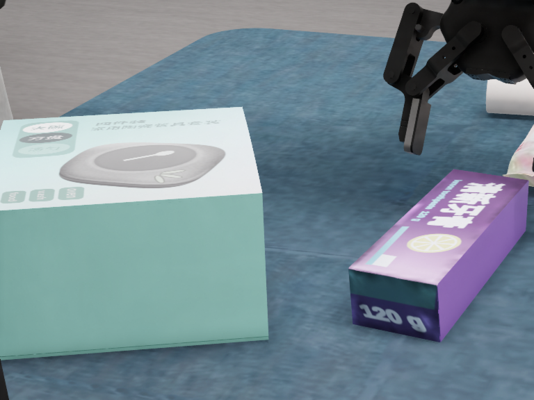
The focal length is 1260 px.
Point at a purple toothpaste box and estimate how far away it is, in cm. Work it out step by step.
Pixel: (451, 237)
Endpoints: (399, 220), (483, 285)
Apparent size = √((483 − 399)² + (285 − 220)²) = 106 px
Actual size ≈ 6.8 cm
Distance = focal length × actual size / apparent size = 1260 × 6.8 / 106 = 80.8 cm
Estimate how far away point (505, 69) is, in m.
0.86
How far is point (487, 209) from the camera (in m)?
0.84
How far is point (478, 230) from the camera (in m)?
0.81
